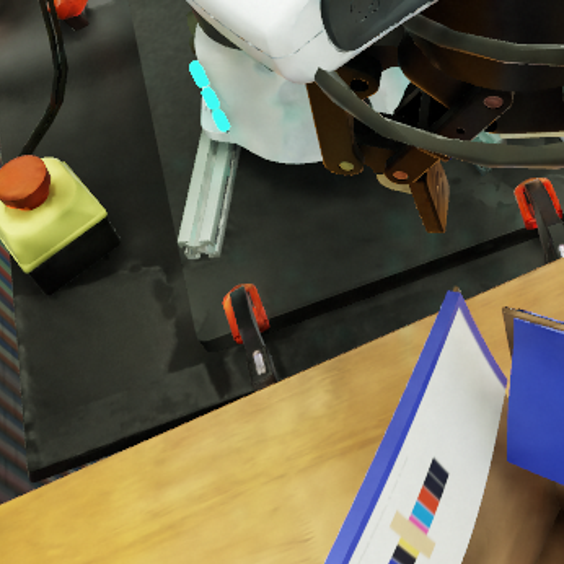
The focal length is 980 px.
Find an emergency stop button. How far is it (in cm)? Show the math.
Location: (75, 227)
Edge pixels: (7, 163), (86, 270)
Size in pixels = √((86 − 7)² + (270 − 163)²) = 133 px
True size ≈ 10.4 cm
Distance = focal length × true size ÷ size in pixels = 980 × 10.4 ÷ 133 = 76.6 cm
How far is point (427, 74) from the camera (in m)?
0.29
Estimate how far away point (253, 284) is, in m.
0.75
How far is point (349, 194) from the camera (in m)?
0.77
